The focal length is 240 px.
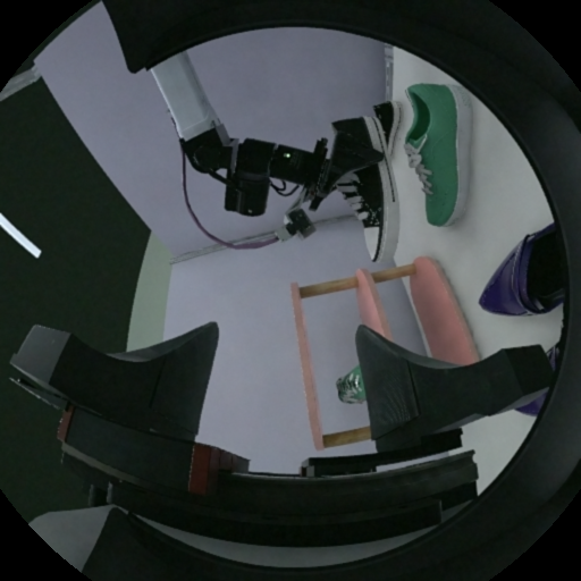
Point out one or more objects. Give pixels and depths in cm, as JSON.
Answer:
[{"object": "black shoe", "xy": [381, 224], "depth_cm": 32.0}, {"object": "green shoe", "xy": [443, 193], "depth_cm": 33.8}, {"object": "pink shoe shelf", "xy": [446, 336], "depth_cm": 46.9}]

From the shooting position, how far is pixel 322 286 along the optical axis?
0.603m

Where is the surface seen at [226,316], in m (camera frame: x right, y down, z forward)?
(-0.234, 0.093, 0.859)

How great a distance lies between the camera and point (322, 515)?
0.025 m

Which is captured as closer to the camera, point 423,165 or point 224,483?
point 224,483

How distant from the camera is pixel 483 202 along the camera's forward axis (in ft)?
0.954

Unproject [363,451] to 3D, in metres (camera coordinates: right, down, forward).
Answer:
(0.211, 0.463, 0.570)

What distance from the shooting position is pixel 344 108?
573 millimetres

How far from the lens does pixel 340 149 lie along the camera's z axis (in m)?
0.292

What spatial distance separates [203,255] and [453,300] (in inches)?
37.65

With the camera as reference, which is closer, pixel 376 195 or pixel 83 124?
pixel 376 195

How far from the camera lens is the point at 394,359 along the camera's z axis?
9.8 cm

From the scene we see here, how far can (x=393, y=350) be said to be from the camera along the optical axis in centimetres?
10.1

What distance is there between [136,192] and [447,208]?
94.5 cm

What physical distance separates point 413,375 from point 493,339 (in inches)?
16.09

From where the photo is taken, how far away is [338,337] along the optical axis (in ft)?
2.467

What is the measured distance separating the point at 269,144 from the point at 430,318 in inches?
20.93

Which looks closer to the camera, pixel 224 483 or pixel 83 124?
pixel 224 483
